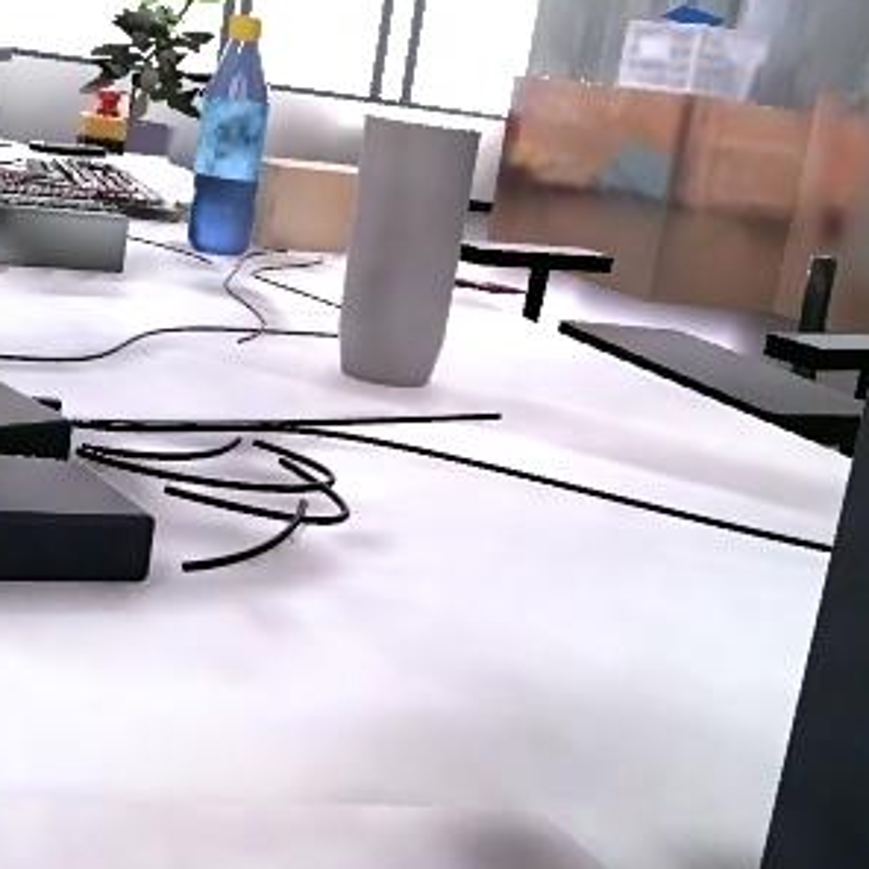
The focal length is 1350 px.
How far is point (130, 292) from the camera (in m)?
1.08
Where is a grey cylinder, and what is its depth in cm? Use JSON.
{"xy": [409, 157], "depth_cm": 84.0}
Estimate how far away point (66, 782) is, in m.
0.36
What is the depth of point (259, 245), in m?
1.45
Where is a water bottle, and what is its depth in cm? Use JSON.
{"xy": [221, 154], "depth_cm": 132.0}
